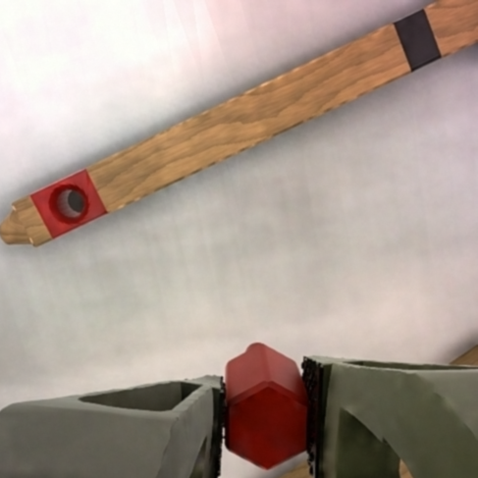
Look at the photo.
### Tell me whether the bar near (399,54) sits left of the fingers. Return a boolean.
False

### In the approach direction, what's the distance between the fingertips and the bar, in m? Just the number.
0.057

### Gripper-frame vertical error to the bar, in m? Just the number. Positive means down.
-0.083

